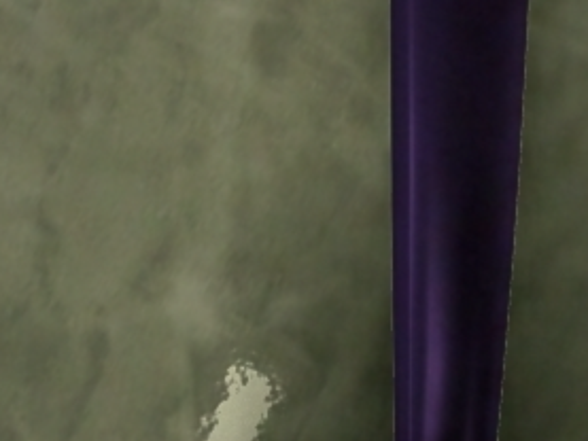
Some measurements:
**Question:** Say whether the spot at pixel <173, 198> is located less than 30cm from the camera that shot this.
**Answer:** Yes.

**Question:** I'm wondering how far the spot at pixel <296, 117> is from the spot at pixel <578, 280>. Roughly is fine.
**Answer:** 4cm.

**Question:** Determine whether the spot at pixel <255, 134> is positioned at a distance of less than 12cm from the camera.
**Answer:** No.

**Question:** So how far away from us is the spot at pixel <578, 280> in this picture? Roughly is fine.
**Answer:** 15cm.

